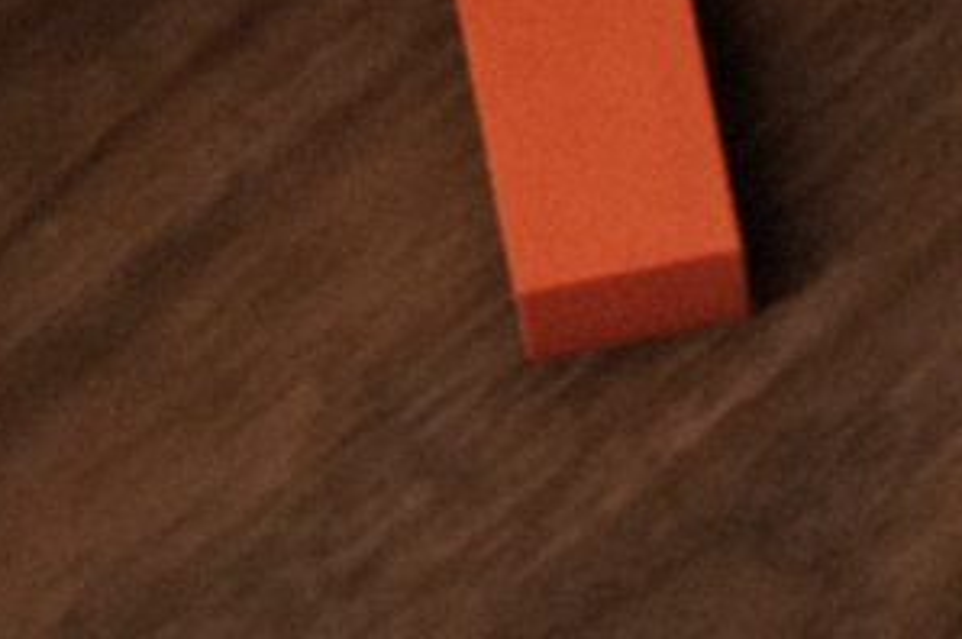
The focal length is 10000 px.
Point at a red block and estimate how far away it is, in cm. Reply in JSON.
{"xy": [611, 233], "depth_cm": 128.7}
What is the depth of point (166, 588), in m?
1.300
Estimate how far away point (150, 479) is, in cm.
130.6
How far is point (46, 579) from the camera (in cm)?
130.1
